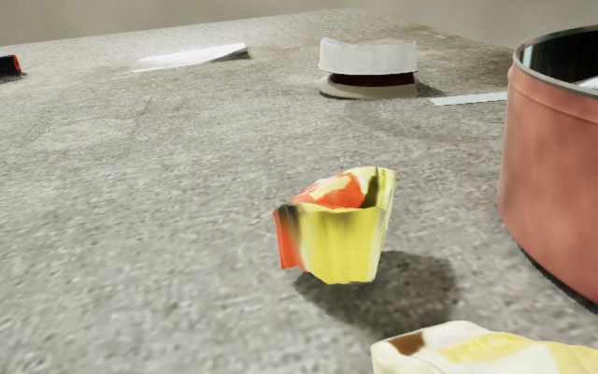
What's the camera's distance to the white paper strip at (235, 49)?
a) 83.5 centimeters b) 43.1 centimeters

a

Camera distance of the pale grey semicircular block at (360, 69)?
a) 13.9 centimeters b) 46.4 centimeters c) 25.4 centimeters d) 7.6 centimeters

b

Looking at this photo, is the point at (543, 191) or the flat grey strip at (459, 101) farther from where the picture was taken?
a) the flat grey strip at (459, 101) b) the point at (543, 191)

a

